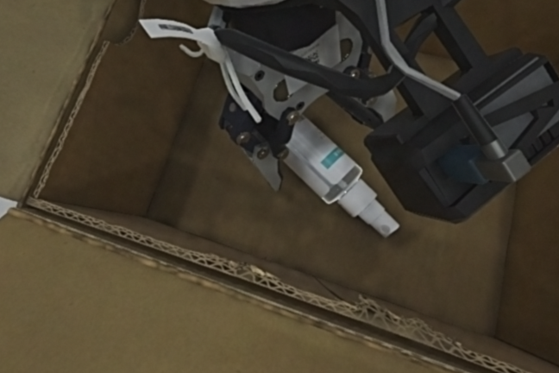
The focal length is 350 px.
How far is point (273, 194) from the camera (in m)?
0.308
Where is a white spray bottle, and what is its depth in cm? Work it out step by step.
Location: (310, 146)
Endpoints: (323, 199), (356, 163)
Size in the image = √((356 - 323)² + (199 - 163)²) = 49 px
True size ≈ 3.8 cm
Depth = focal length · true size / size in the image = 350 · 3.8 / 49 = 27.1 cm
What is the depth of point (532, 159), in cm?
12.3
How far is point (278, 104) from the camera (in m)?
0.191
